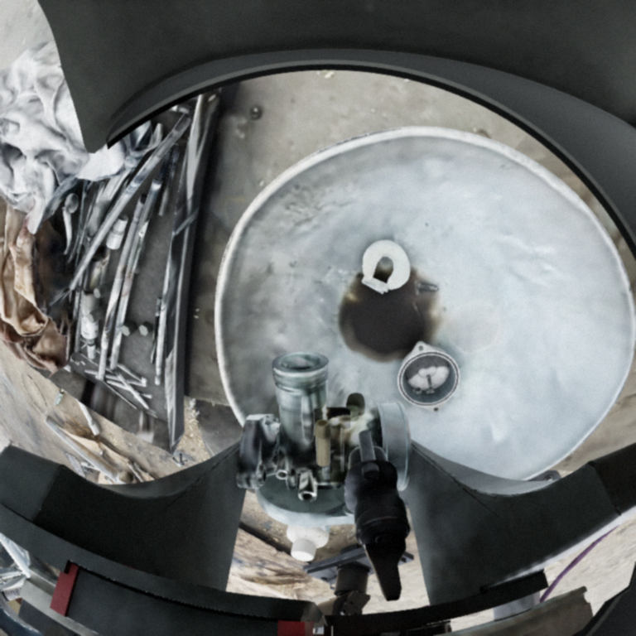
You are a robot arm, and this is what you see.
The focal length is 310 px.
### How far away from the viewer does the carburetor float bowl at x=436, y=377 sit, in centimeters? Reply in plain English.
It's roughly 27.3 cm from the lens.

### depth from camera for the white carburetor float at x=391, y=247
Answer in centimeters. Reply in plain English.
Somewhere near 23.6 cm.

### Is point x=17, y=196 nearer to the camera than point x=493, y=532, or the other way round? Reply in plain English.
Point x=493, y=532, I think.

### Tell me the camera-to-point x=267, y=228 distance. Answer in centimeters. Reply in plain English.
That's 18.9 cm.

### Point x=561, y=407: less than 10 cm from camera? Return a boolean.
False

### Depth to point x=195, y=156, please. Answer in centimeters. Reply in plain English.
It's roughly 22.0 cm from the lens.

